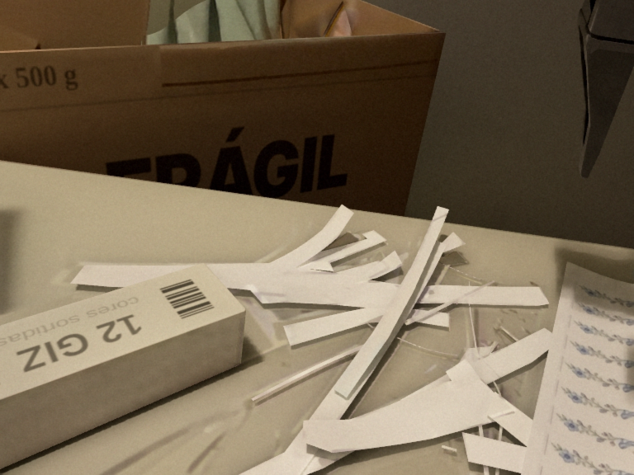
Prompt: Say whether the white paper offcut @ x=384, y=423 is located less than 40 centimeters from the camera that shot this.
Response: yes

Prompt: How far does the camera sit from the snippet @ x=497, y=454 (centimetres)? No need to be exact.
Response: 28

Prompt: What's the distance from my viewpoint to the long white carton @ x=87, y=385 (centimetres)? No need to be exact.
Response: 26

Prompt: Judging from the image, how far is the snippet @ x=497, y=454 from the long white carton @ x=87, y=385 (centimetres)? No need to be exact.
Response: 19

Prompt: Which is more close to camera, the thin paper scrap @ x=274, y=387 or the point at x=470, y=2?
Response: thin paper scrap @ x=274, y=387

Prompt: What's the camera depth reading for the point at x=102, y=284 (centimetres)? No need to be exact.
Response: 36

